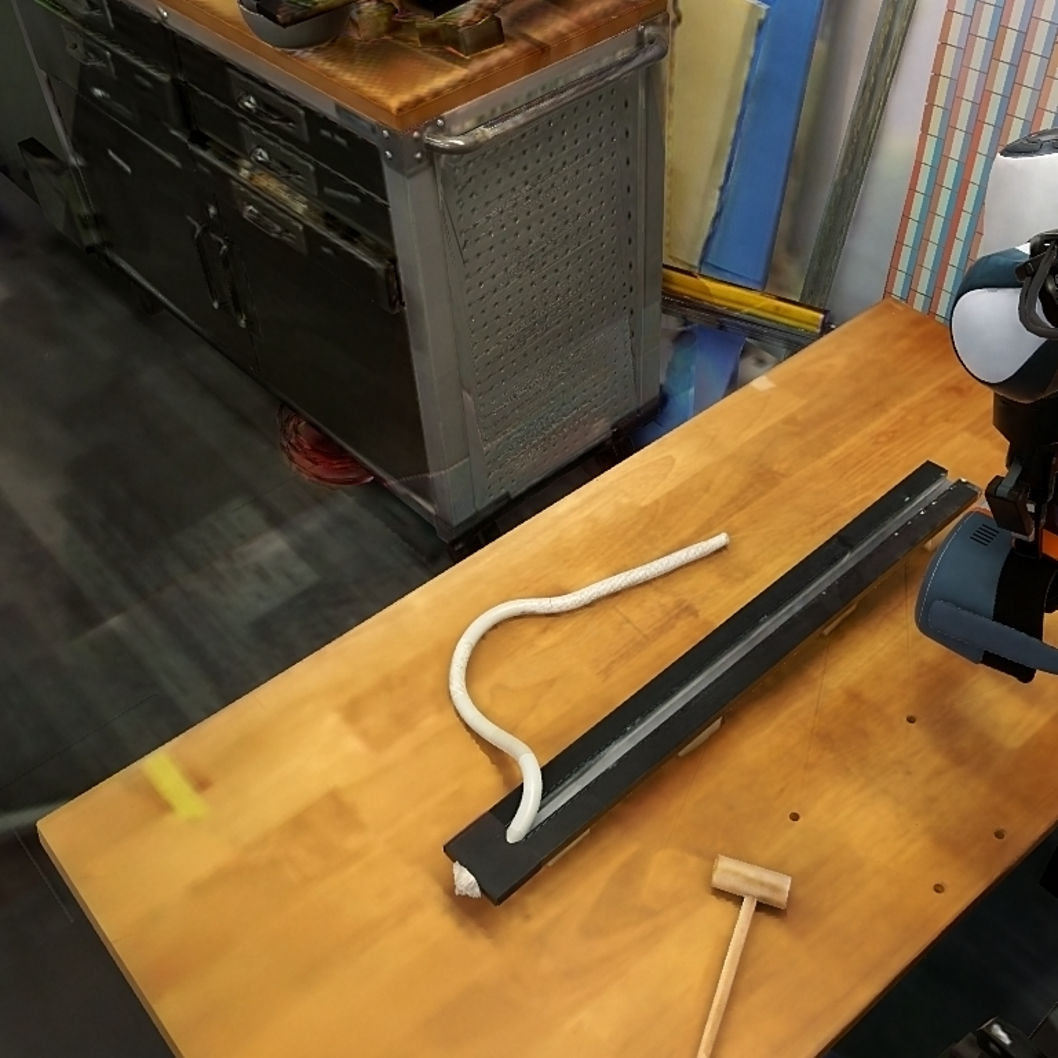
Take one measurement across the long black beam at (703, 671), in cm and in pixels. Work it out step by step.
Physical size ≈ 6.9 cm
Opposite edges: (687, 651), (732, 707)
Size in pixels = √((732 - 687)² + (707 - 651)²) = 72 px
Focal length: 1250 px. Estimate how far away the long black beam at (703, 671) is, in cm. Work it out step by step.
Depth = focal length × physical size / size in pixels = 1250 × 6.9 / 72 = 119.8 cm
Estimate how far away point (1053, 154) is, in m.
0.84
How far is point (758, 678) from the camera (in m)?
1.15
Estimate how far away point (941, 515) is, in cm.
128.2
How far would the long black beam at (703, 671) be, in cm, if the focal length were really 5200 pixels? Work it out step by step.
Depth = focal length × physical size / size in pixels = 5200 × 6.9 / 72 = 498.3 cm
